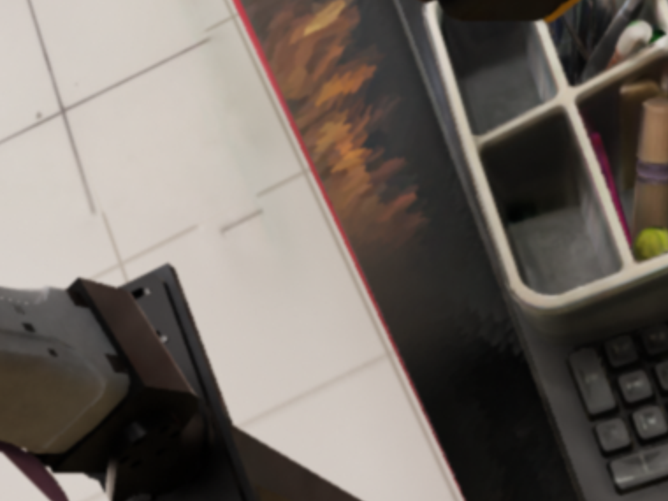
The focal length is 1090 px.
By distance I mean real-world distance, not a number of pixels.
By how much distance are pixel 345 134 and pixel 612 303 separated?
0.753 ft

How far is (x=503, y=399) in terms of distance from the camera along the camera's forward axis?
0.604 meters

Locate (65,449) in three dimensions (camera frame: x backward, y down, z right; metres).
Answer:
(-0.495, 0.090, -0.121)

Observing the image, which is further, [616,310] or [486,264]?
[486,264]

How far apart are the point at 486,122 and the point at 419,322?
0.121m

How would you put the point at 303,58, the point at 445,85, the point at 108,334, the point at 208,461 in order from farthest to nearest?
the point at 303,58
the point at 208,461
the point at 445,85
the point at 108,334

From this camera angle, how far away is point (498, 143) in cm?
54.3

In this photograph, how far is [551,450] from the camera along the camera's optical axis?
0.589 m

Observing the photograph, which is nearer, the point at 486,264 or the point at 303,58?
the point at 486,264

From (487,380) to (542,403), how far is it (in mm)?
32

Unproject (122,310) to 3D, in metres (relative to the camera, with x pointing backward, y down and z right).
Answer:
(-0.526, 0.029, -0.102)

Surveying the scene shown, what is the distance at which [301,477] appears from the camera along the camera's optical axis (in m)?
0.869

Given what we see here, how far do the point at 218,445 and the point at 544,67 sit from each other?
0.275 meters

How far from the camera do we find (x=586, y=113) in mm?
531

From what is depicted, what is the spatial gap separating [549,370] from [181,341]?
214mm

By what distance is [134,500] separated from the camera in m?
0.616

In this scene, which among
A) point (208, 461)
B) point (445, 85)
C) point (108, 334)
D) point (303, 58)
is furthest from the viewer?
point (303, 58)

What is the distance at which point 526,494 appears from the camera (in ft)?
1.919

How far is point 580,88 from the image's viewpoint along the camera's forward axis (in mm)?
518

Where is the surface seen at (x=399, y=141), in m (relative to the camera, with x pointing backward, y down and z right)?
(-0.671, -0.067, 0.041)

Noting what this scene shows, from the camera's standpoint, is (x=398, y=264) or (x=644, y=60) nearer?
(x=644, y=60)

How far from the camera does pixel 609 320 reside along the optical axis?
1.777ft

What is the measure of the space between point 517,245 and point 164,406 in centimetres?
21.1
